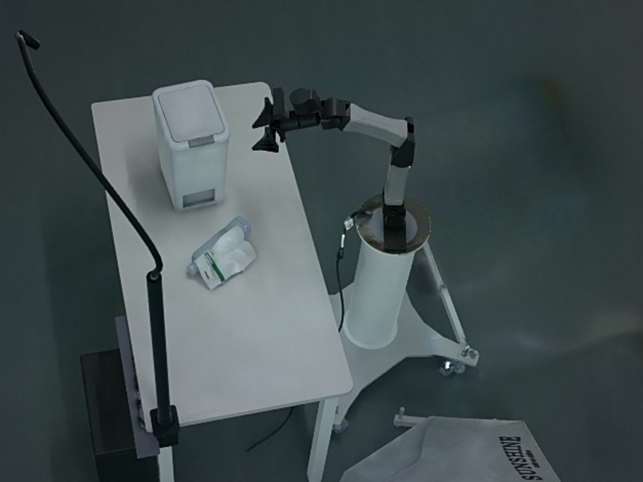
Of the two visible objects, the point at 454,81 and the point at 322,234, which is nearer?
the point at 322,234

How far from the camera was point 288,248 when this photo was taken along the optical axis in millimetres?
3546

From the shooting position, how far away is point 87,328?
4.18m

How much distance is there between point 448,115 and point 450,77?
0.720 ft

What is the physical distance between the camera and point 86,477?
12.686 feet

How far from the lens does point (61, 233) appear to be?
4.41 meters

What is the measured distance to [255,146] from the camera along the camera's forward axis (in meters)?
3.23

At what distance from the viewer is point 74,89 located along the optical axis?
4814 millimetres

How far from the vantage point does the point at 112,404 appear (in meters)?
3.53

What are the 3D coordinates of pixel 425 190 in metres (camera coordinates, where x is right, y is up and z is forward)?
(0.421, 0.206, 4.664)

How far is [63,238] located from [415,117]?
1.56 m

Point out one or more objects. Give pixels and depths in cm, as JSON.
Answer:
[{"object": "blue water bottle", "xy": [205, 246], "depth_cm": 346.1}, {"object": "white trash can", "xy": [206, 126], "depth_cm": 334.3}]

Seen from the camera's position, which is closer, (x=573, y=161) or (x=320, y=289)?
(x=320, y=289)

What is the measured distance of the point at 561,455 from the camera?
4051mm

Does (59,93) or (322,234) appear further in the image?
(59,93)

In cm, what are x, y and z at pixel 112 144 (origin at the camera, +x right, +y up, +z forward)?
(-67.8, 31.4, 372.0)

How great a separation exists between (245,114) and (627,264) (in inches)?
67.04

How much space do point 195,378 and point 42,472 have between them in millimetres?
915
